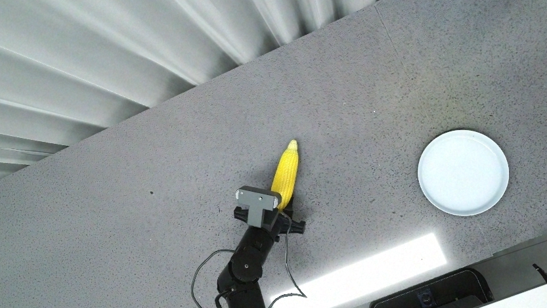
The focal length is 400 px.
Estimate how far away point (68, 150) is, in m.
0.977
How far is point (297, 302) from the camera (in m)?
0.849
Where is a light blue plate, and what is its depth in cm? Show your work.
Location: (455, 173)
Edge pixels: (463, 130), (463, 216)
Span in pixels = 216 - 130 = 86 px
True span ≈ 16.9 cm
Distance from the camera = focal length × true span / span in pixels = 400 × 16.9 / 86 = 78.6 cm
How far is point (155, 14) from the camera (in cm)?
69.7
